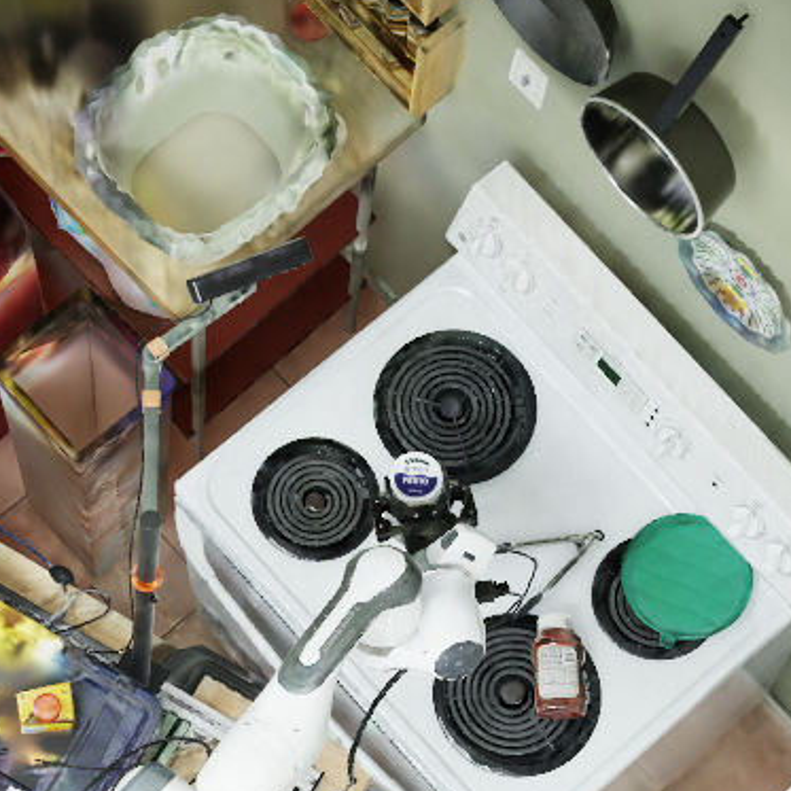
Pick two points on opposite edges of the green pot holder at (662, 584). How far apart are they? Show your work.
Real size: about 19.3 cm
Edge pixels: (639, 530), (725, 627)
Size in pixels = sqrt((725 - 639)^2 + (627 - 530)^2) = 130 px
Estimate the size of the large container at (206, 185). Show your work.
Real size: about 36.4 cm
Edge pixels: (118, 216), (296, 53)
Size in pixels = sqrt((296 - 118)^2 + (216 - 53)^2) = 241 px
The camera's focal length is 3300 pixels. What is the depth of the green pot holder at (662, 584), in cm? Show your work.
Depth = focal length * real size / size in pixels = 3300 * 19.3 / 130 = 489.9 cm
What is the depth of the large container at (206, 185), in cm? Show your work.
Depth = focal length * real size / size in pixels = 3300 * 36.4 / 241 = 498.4 cm
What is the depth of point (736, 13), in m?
3.990
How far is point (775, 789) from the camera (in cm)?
567.4
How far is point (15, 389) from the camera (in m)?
5.044
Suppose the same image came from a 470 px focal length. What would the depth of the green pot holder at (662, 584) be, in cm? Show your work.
Depth = focal length * real size / size in pixels = 470 * 19.3 / 130 = 69.8 cm
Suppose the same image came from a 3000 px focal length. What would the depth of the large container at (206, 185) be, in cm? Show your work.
Depth = focal length * real size / size in pixels = 3000 * 36.4 / 241 = 453.1 cm
